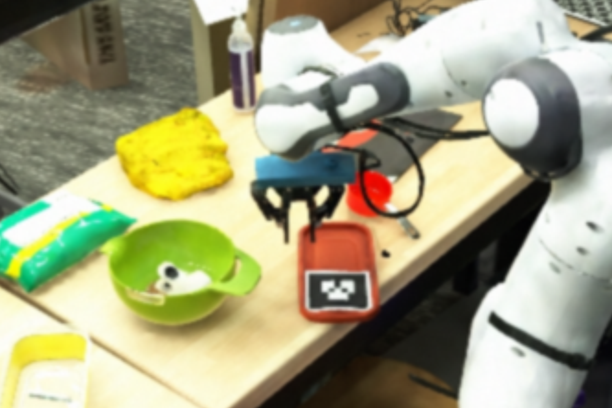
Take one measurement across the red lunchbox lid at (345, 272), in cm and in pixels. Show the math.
Real span ≈ 11.6 cm
Opposite edges: (298, 272), (376, 272)
Span in the image = 376 - 298 = 78 px
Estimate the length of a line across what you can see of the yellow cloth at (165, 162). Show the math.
Real span ≈ 18.0 cm
Opposite edges: (128, 179), (221, 139)
Span in the image = √((221 - 128)² + (179 - 139)²) = 101 px
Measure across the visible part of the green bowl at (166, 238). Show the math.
Real span ≈ 19.0 cm
Opposite edges: (117, 295), (234, 244)
Span in the image = √((234 - 117)² + (295 - 244)²) = 128 px
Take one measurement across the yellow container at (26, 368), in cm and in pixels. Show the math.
Real span ≈ 12.0 cm
Opposite edges: (0, 376), (89, 381)
Span in the image = √((89 - 0)² + (381 - 376)²) = 89 px
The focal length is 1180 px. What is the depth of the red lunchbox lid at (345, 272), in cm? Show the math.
Distance from the camera = focal length × real span / span in the image = 1180 × 11.6 / 78 = 175.5 cm
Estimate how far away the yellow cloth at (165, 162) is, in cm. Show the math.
Distance from the camera = focal length × real span / span in the image = 1180 × 18.0 / 101 = 210.3 cm
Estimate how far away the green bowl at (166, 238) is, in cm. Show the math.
Distance from the camera = focal length × real span / span in the image = 1180 × 19.0 / 128 = 175.2 cm
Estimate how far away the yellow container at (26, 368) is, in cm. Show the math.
Distance from the camera = focal length × real span / span in the image = 1180 × 12.0 / 89 = 159.1 cm
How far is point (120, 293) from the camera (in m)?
1.68
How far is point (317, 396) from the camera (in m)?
2.00
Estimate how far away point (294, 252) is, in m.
1.84
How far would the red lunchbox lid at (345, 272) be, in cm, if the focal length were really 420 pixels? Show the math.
Distance from the camera = focal length × real span / span in the image = 420 × 11.6 / 78 = 62.5 cm
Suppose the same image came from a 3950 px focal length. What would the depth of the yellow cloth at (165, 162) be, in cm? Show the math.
Distance from the camera = focal length × real span / span in the image = 3950 × 18.0 / 101 = 704.0 cm
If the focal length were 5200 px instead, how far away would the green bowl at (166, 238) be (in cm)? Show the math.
Distance from the camera = focal length × real span / span in the image = 5200 × 19.0 / 128 = 771.9 cm
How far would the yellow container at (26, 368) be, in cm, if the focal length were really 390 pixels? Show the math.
Distance from the camera = focal length × real span / span in the image = 390 × 12.0 / 89 = 52.6 cm
